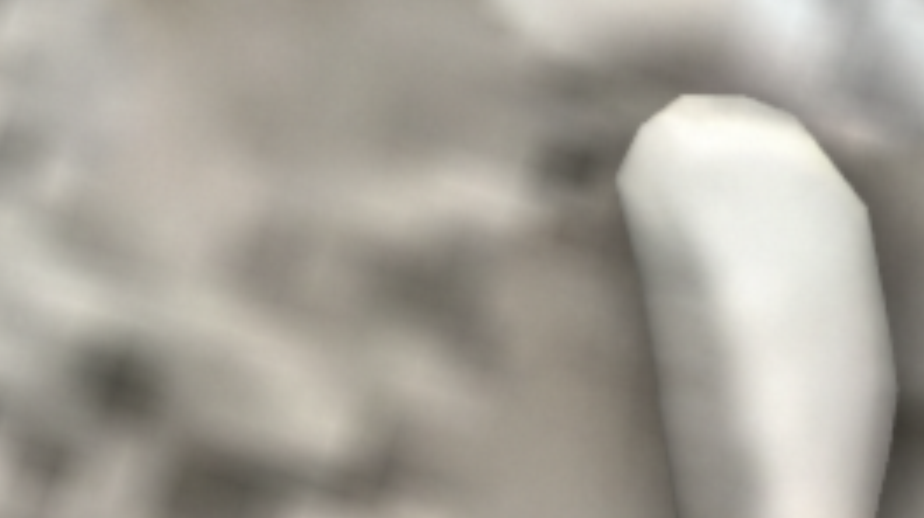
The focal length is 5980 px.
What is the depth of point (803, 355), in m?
0.399
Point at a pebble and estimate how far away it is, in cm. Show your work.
Pixel: (768, 260)
Opposite edges: (658, 400), (891, 360)
Size in the image = √((891 - 658)² + (400 - 360)²) = 236 px
Actual size ≈ 1.6 cm
Distance = focal length · actual size / size in the image = 5980 · 1.6 / 236 = 40.5 cm
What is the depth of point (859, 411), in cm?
39.9
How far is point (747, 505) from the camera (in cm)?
39.6
